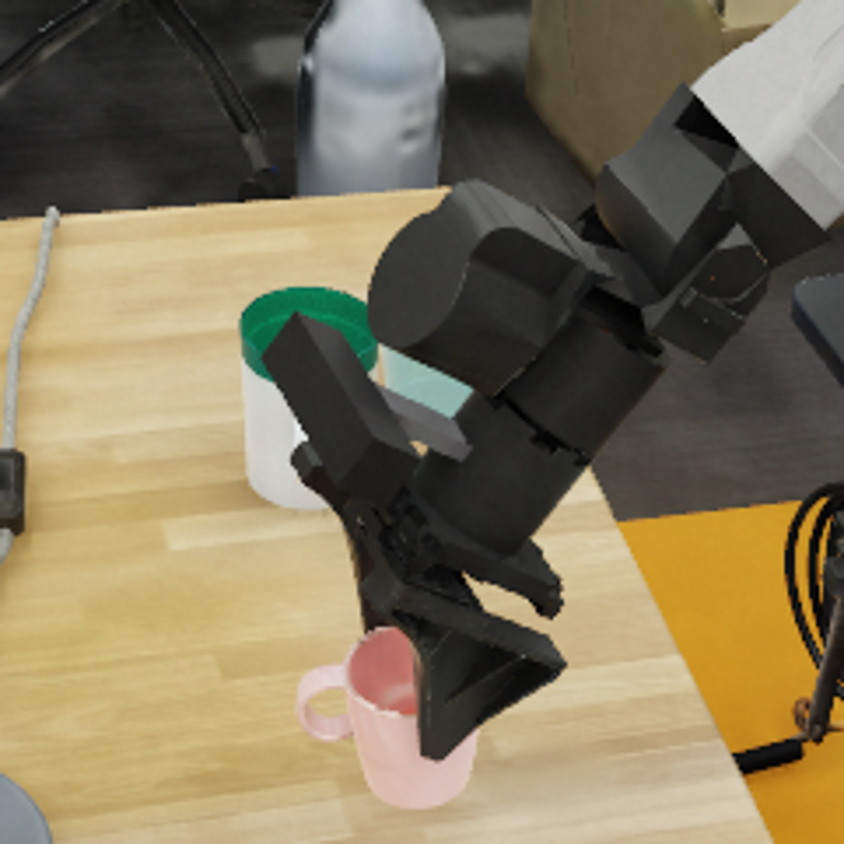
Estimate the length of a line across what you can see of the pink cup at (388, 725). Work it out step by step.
True size ~ 8.0 cm
Endpoints: (341, 665), (447, 801)
Size in pixels = sqrt((447 - 341)**2 + (801 - 665)**2) = 172 px
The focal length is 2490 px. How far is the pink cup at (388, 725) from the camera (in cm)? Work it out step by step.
Depth = focal length * true size / size in pixels = 2490 * 8.0 / 172 = 115.8 cm
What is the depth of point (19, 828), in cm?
114.1
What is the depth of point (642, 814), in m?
1.20
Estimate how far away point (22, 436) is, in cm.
137.9
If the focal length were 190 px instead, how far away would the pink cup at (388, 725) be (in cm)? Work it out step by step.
Depth = focal length * true size / size in pixels = 190 * 8.0 / 172 = 8.8 cm
